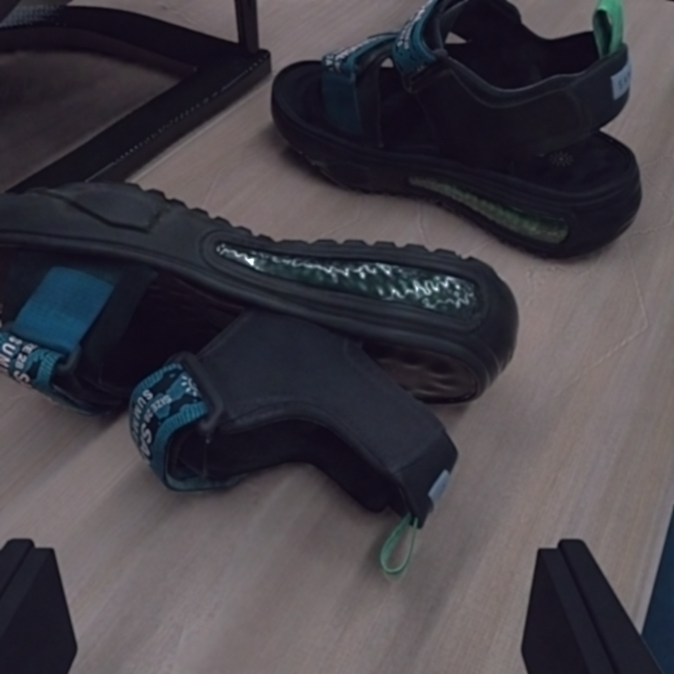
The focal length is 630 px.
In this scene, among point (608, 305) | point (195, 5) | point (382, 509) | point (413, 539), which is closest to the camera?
point (413, 539)

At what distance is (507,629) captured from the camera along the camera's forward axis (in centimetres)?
18.3

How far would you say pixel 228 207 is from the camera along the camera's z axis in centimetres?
31.6

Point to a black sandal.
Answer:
(223,305)

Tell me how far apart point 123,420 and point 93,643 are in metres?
0.08

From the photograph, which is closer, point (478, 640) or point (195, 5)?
point (478, 640)

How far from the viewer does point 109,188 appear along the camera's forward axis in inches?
7.09

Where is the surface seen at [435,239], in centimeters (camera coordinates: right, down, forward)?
(4.6, -4.6, 29.9)

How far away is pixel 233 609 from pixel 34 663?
10.5 cm

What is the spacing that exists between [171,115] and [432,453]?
26.2cm

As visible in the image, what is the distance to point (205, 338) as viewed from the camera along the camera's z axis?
240 millimetres

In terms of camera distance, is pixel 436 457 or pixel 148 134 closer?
pixel 436 457

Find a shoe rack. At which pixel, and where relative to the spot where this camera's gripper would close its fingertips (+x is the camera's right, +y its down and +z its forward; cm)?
(226,70), offset (-6.1, -20.3, 28.7)

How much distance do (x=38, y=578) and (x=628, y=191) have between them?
10.57 inches

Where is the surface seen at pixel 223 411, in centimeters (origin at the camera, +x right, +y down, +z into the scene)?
(-2.9, 1.9, 16.2)

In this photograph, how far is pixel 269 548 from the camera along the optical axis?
199 millimetres

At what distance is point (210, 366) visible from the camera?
17.4cm

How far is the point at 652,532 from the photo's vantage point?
20.3cm

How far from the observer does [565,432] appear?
0.23 m
